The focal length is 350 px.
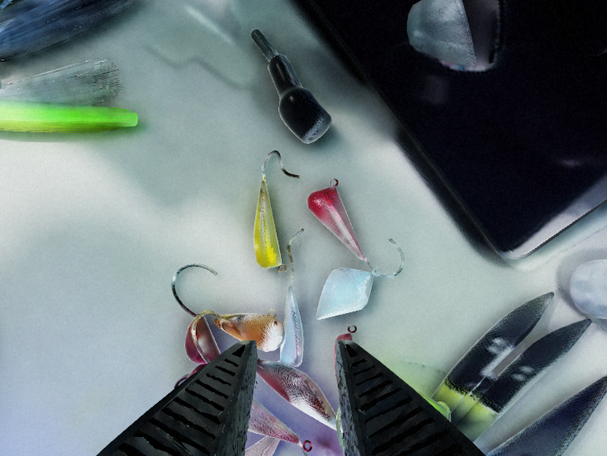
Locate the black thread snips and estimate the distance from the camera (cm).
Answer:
[480,388], 16.0 cm

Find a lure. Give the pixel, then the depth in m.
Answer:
(65, 100), 0.173 m

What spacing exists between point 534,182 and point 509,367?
0.290ft

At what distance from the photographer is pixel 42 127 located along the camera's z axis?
0.167 m

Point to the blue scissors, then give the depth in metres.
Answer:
[523, 449], 0.156 metres

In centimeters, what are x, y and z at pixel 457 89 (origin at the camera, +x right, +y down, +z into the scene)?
(7.7, -6.9, 17.3)

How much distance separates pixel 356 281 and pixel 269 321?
0.140 ft

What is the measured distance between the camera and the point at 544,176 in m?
0.167

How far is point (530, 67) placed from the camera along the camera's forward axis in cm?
17.2

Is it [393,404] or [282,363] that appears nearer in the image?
[393,404]

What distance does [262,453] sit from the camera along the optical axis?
5.90 inches

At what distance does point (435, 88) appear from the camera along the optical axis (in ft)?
0.569

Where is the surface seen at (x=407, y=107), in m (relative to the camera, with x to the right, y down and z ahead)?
(0.052, -0.060, 0.173)

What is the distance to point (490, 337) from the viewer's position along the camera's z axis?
16.3cm

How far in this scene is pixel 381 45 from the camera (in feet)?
0.579

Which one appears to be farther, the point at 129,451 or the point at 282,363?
the point at 282,363

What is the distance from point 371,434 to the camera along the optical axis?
0.071 m

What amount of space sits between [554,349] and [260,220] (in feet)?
0.497

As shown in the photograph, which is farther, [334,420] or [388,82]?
[388,82]

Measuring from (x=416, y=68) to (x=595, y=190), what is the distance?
104 mm
